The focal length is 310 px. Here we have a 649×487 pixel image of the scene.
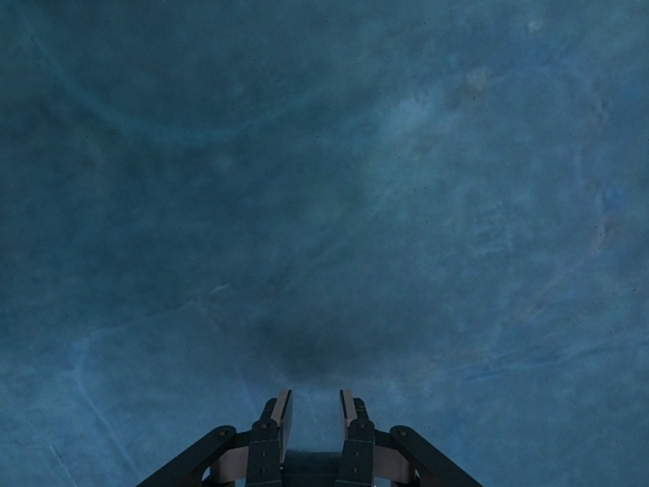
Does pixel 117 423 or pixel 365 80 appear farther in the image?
pixel 117 423

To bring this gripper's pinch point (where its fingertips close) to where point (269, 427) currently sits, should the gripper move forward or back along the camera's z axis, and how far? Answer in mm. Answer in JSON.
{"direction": "back", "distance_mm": 40}

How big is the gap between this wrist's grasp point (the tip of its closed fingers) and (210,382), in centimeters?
8.0

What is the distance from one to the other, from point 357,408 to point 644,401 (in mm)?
213

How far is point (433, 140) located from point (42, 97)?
0.740 ft

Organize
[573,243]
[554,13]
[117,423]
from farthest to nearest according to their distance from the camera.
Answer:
[117,423] → [573,243] → [554,13]

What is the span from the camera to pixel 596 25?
0.169 meters

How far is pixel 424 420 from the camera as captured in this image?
0.224 meters

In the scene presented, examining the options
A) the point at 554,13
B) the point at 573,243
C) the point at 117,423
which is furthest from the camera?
the point at 117,423

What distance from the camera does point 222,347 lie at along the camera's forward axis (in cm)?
21.2

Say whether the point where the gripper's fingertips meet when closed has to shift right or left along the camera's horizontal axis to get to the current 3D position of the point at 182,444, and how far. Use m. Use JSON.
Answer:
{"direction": "left", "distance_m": 0.099}

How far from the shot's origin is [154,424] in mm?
226

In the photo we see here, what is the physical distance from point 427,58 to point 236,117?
0.367 ft

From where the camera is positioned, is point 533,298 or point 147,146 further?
point 533,298

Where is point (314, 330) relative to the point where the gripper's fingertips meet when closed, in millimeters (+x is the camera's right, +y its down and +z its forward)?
(-1, -42, 21)

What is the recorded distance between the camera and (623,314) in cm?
20.6

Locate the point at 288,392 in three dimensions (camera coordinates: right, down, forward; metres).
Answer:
(-0.021, 0.089, 0.186)

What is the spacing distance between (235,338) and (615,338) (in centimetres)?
25.6

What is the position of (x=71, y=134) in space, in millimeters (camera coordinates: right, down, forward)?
(-148, -64, 182)

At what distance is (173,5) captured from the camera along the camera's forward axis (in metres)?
0.167

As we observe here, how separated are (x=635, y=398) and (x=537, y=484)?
0.312 feet

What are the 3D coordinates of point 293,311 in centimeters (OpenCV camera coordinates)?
(-2.0, 4.5, 20.6)

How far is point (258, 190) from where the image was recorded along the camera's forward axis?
0.189m

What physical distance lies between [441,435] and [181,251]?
0.734ft

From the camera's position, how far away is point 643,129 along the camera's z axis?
0.593ft

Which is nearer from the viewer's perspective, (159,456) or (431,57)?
(431,57)

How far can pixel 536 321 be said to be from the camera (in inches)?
8.16
